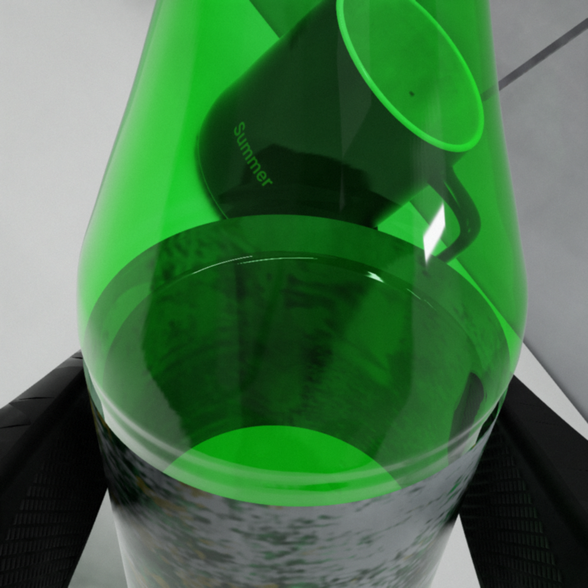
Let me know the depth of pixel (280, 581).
Estimated at 8.7 cm.

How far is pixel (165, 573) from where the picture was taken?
Looks like 9.5 cm.

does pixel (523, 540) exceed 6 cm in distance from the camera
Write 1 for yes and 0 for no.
1

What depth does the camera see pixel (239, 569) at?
Maybe 8.6 cm.

